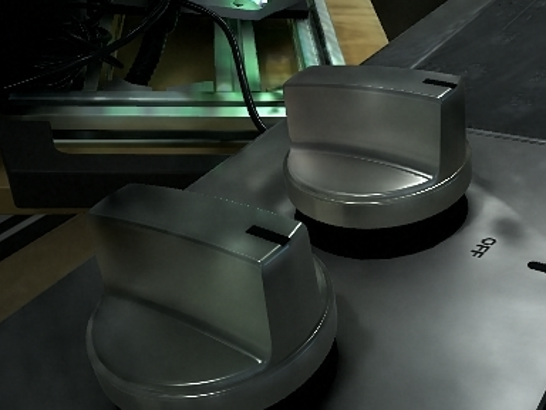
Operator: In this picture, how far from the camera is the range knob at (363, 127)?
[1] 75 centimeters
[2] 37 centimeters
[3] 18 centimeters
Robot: [3] 18 centimeters
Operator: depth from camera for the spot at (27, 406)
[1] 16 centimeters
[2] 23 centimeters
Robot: [1] 16 centimeters
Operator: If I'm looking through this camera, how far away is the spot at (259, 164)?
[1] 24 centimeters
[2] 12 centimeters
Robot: [1] 24 centimeters
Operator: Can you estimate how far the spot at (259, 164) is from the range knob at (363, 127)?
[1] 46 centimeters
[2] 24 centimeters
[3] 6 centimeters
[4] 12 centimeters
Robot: [3] 6 centimeters
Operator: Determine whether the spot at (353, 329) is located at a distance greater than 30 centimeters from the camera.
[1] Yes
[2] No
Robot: [2] No
